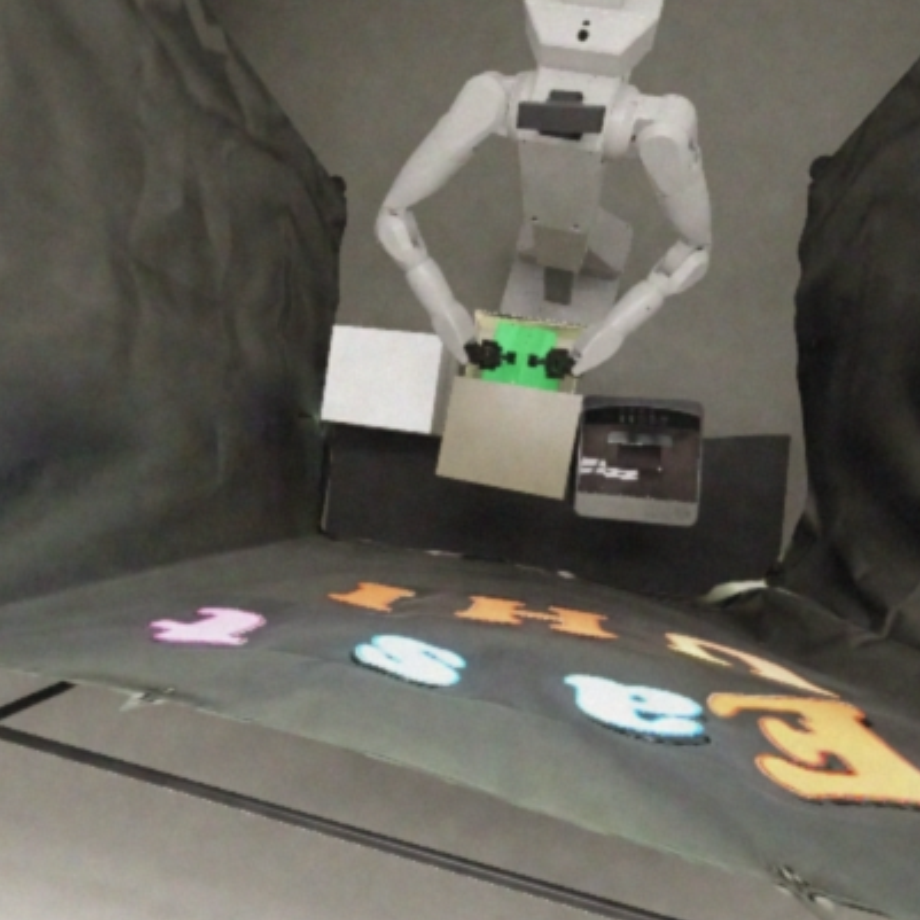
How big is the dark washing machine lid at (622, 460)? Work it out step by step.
Real size ~ 41.1 cm
Edge pixels: (580, 457), (696, 466)
Size in the image = sqrt((696 - 580)**2 + (466 - 457)**2) = 116 px
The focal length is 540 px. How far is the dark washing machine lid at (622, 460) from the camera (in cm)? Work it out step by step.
Depth = focal length * real size / size in the image = 540 * 41.1 / 116 = 191.3 cm
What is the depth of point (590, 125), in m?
1.08
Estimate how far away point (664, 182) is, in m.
1.32
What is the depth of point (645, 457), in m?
2.01
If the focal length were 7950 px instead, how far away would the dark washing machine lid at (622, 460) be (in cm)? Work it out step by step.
Depth = focal length * real size / size in the image = 7950 * 41.1 / 116 = 2816.8 cm
